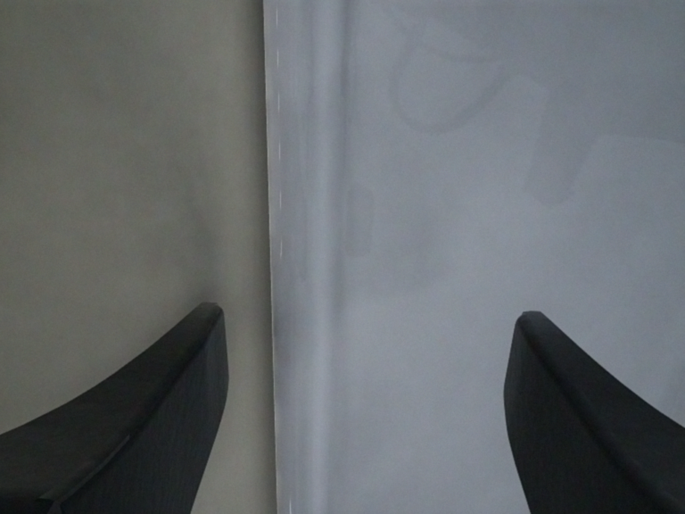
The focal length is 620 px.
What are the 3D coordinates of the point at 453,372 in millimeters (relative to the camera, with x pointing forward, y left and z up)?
(180, -32, -33)

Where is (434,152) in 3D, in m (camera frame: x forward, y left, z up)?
(0.141, -0.021, 0.024)

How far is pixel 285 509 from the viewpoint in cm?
15.6

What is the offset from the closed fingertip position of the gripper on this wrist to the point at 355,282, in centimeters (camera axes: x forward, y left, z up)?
(1.7, 0.3, 1.3)

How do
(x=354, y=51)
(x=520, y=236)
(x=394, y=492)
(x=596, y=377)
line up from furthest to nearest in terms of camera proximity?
1. (x=394, y=492)
2. (x=520, y=236)
3. (x=354, y=51)
4. (x=596, y=377)

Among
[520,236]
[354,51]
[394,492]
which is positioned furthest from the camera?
[394,492]

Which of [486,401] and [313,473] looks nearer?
[313,473]

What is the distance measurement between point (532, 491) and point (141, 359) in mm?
72

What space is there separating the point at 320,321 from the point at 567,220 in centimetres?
8.0

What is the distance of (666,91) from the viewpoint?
0.554ft

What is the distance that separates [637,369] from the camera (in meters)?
0.229

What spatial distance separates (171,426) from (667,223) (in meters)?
0.168

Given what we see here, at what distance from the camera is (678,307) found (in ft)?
0.732

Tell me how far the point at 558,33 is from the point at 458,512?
158 millimetres

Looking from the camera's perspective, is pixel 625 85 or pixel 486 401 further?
pixel 486 401

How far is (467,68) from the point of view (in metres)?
0.135

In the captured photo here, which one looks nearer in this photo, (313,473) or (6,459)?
(6,459)

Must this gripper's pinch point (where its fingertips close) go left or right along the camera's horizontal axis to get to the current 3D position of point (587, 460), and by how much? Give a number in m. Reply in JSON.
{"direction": "right", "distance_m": 0.029}

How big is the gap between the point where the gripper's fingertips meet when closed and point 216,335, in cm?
3.2

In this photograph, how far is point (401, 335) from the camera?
0.163 m

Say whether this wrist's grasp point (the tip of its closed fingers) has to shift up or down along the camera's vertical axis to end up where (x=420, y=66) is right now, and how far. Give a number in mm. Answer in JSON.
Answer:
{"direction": "up", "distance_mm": 59}

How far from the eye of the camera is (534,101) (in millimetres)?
148

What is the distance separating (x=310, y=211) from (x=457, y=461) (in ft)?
0.388

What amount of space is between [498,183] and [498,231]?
0.046ft

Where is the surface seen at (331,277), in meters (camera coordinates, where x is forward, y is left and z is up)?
(0.141, 0.003, -0.005)

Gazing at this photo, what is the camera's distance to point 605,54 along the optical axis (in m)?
0.152

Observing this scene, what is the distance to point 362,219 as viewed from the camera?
140 mm
